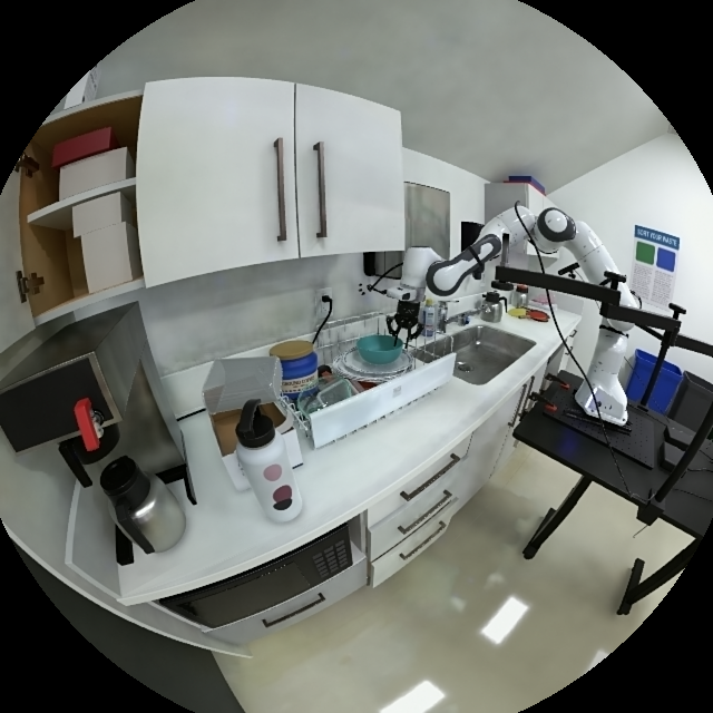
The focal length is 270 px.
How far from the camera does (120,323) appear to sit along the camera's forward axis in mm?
343

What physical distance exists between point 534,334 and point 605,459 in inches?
42.11

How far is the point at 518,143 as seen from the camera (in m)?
0.995

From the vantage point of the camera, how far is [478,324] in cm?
159.7

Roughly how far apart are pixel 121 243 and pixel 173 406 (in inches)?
23.55

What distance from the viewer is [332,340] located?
43.41 inches

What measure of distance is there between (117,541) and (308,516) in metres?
0.460

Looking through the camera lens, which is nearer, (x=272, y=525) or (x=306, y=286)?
(x=272, y=525)

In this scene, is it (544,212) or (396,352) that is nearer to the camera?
(544,212)

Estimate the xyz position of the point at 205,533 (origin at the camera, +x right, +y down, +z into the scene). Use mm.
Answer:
(-320, 374, 422)

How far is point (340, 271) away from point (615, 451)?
3.853 ft

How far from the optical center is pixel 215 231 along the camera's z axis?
45.1 cm

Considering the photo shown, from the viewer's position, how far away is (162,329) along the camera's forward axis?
2.289 feet

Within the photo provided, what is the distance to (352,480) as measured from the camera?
0.582 metres

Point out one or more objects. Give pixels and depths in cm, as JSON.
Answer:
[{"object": "white water bottle", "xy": [267, 486], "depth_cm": 41.4}, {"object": "drawer", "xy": [314, 596], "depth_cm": 65.7}, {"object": "white dish rack", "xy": [382, 398], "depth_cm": 72.4}, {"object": "jug", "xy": [121, 479], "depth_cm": 32.2}, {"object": "cabinet door", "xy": [357, 199], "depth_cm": 61.2}]

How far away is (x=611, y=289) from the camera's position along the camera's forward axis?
242 millimetres

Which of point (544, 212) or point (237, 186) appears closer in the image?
point (237, 186)

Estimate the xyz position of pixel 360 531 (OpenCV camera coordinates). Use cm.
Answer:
(1.1, 51.3, 67.3)
